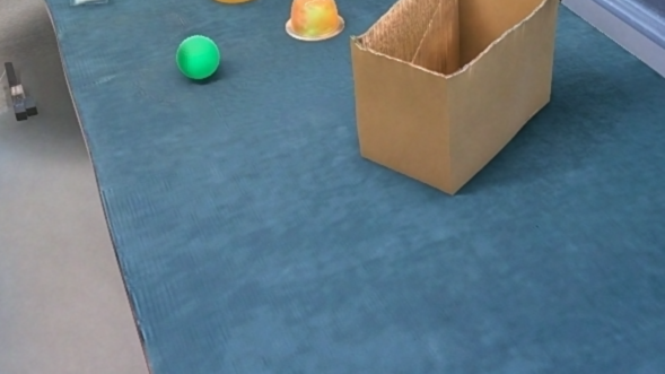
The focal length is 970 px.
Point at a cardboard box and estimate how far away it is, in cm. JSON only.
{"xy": [412, 118], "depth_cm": 105.7}
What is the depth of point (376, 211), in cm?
106.3
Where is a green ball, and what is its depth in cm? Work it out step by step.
Pixel: (201, 50)
Opposite edges: (176, 57), (219, 57)
Span in pixels = 219 - 176 = 43 px
Physical span ≈ 5.8 cm
Depth = focal length × physical span / span in pixels = 970 × 5.8 / 43 = 130.8 cm
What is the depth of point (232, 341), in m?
0.924
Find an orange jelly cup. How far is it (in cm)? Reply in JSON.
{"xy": [305, 20], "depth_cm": 139.7}
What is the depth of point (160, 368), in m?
0.905
